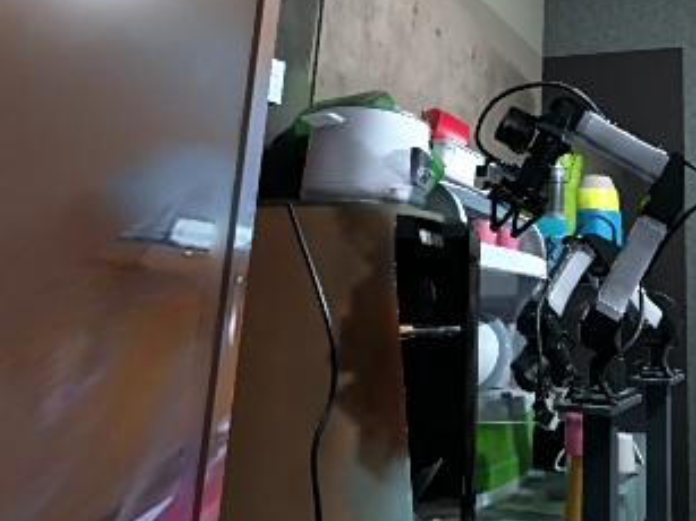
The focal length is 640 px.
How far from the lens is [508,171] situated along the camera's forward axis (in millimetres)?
1196

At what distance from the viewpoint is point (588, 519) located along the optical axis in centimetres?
105.9

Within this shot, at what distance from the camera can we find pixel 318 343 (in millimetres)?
1052

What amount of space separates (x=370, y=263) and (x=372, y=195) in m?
0.152

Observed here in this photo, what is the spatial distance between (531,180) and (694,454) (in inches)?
67.40

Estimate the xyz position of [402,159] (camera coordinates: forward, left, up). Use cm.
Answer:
(116.1, -9.3, 17.9)

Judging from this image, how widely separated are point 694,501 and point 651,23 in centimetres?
193.9

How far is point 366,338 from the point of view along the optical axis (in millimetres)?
1038

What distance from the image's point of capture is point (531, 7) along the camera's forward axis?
2616 millimetres

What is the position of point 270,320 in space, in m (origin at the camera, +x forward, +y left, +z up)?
(1.091, 0.111, -0.089)

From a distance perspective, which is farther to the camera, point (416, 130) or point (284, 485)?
point (416, 130)

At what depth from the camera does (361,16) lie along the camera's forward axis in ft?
5.705

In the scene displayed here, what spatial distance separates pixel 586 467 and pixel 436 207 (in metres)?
0.682

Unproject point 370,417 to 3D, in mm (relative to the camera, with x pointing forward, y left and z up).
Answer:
(1032, -38, -235)

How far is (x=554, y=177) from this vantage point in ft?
6.172

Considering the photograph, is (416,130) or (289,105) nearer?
(416,130)

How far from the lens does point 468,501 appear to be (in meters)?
1.188

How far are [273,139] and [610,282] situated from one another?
2.684ft

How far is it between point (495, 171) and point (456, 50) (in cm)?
106.3

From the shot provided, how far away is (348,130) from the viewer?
1157 mm

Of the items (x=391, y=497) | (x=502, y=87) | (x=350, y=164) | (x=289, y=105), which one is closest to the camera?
(x=391, y=497)

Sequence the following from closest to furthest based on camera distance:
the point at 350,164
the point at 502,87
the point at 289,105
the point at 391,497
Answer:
the point at 391,497 → the point at 350,164 → the point at 289,105 → the point at 502,87
